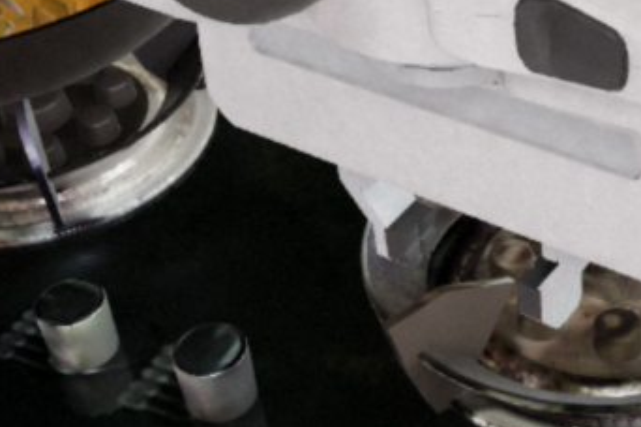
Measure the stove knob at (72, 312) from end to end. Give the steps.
Actual span ≈ 4.9 cm
Endpoints: (62, 281), (91, 368)
Span in the image = √((91 - 62)² + (368 - 281)²) = 92 px
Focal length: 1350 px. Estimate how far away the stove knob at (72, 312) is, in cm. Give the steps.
Distance = focal length × actual span / span in the image = 1350 × 4.9 / 92 = 71.9 cm
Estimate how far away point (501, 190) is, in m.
0.411
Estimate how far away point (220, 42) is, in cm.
45.4
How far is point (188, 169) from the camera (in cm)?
84.3
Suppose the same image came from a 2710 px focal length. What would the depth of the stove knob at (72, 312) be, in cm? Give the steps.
Distance = focal length × actual span / span in the image = 2710 × 4.9 / 92 = 144.3 cm
